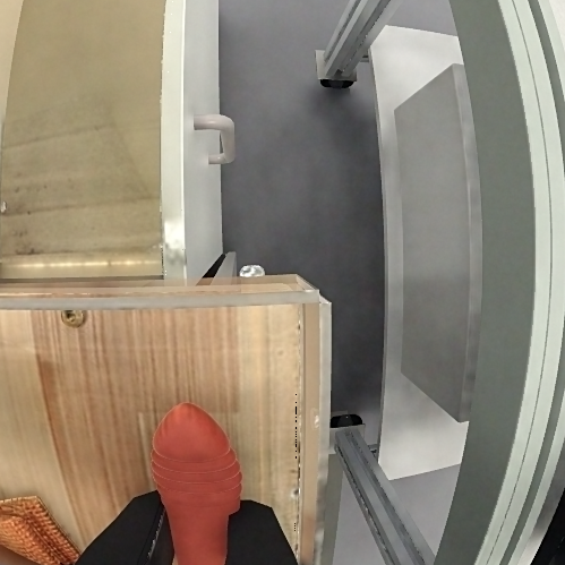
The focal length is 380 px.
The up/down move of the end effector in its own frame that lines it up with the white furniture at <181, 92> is 6.1 in up.
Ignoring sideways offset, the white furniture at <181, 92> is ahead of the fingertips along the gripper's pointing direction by 3.2 in.
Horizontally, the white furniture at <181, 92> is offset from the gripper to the left.
